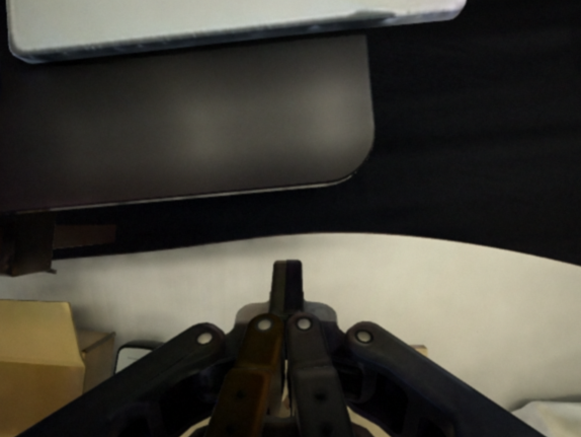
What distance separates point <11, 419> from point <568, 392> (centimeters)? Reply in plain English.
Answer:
Point <568, 392> lies at a distance from point <11, 419> of about 42.2cm.
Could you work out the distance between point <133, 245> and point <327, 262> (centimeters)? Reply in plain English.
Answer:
Measured in 3D, the distance from point <133, 245> to point <327, 262> is 90.7cm.
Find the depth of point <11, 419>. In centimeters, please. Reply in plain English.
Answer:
The camera depth at point <11, 419> is 25.9cm.
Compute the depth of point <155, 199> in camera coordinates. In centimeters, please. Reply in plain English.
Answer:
Relative to the camera, point <155, 199> sits at a depth of 16.1cm.
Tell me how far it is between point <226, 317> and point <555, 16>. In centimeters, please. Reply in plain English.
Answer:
distance from point <226, 317> to point <555, 16> is roughly 126.5cm
